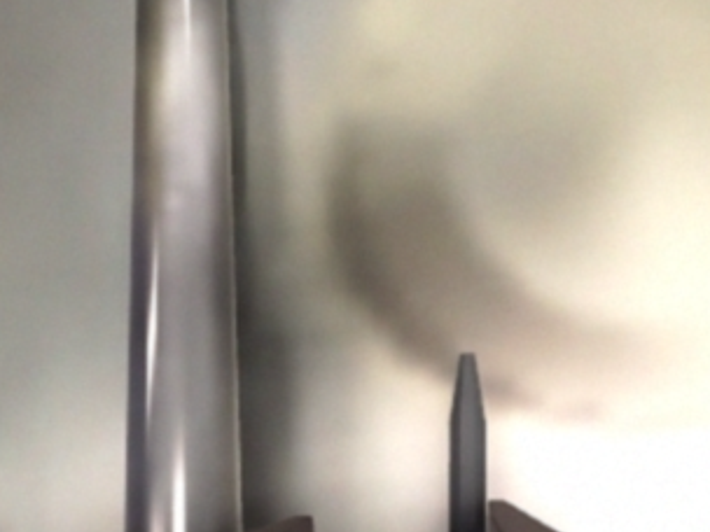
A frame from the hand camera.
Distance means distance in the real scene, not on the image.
Operator: What's the distance between the spot at pixel x=641, y=33 and the spot at pixel x=559, y=110?
Robot: Approximately 2.8 cm.
Operator: Guess how far the spot at pixel x=559, y=110 is from the lens.
Robot: Approximately 15.1 cm.
Operator: What's the depth to the spot at pixel x=641, y=33?
Robot: Approximately 15.5 cm.
Operator: How far from the camera would you say the spot at pixel x=372, y=222 is?
Robot: Approximately 14.9 cm.
Operator: I want to know how far the spot at pixel x=82, y=402 is from the camera.
Robot: Approximately 14.5 cm.
Operator: distance camera the spot at pixel x=398, y=407
Robot: Approximately 13.4 cm.
Operator: distance between the spot at pixel x=337, y=278 and the spot at pixel x=82, y=402?
Robot: Approximately 5.3 cm.
Operator: Is the spot at pixel x=337, y=278 more distant from the camera than 8 cm?
Robot: Yes.
